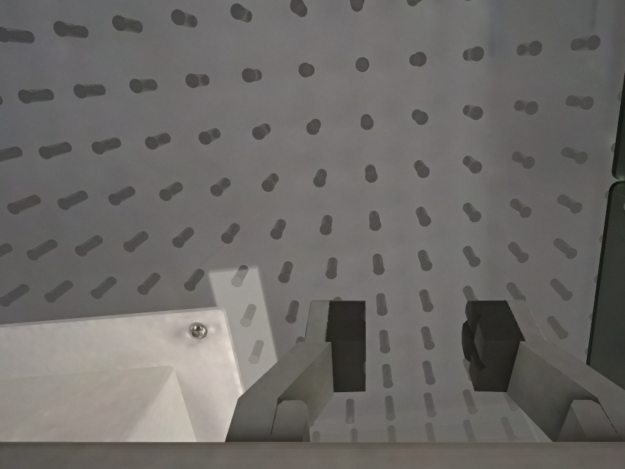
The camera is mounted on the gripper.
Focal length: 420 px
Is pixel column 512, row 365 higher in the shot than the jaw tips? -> No
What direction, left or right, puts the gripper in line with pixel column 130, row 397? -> Left
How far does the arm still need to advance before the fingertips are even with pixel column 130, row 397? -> Roughly 5.1 cm
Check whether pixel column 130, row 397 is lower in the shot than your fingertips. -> Yes
